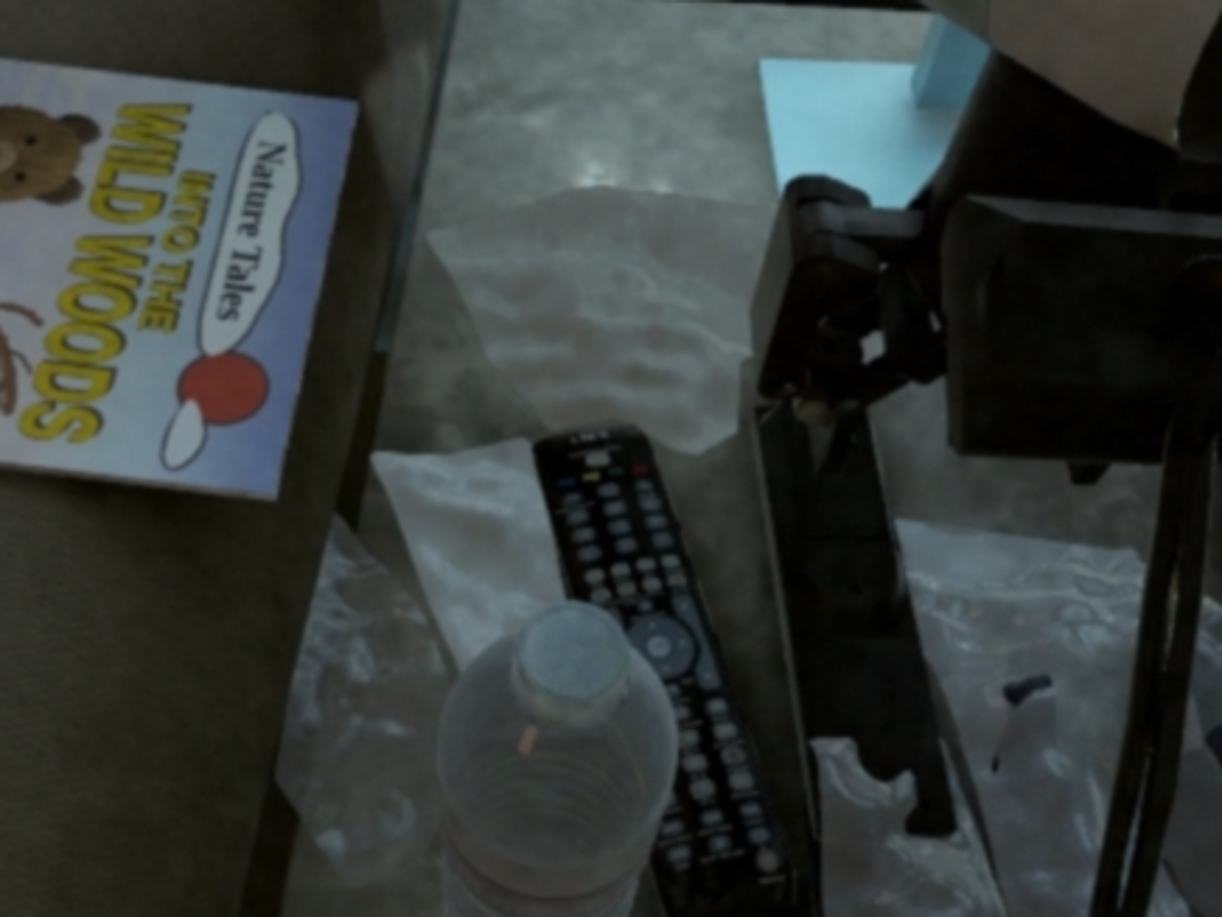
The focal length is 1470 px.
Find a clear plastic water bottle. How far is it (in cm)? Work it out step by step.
Position in the image: (587, 823)
Opposite edges: (437, 799), (656, 832)
Apparent size = √((656 - 437)² + (832 - 799)²) = 221 px
True size ≈ 5.8 cm
Distance from the camera = focal length × true size / apparent size = 1470 × 5.8 / 221 = 38.6 cm
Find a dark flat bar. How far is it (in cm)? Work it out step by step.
Position in the image: (831, 590)
Opposite edges: (782, 637), (913, 611)
Apparent size = √((913 - 782)² + (637 - 611)²) = 134 px
True size ≈ 5.2 cm
Distance from the camera = focal length × true size / apparent size = 1470 × 5.2 / 134 = 57.0 cm
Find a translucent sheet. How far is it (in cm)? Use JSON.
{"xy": [648, 315], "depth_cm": 61.8}
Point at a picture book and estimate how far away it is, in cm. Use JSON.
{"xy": [175, 203], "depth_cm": 45.9}
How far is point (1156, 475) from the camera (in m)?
0.62
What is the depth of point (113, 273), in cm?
44.4
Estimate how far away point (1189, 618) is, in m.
0.23
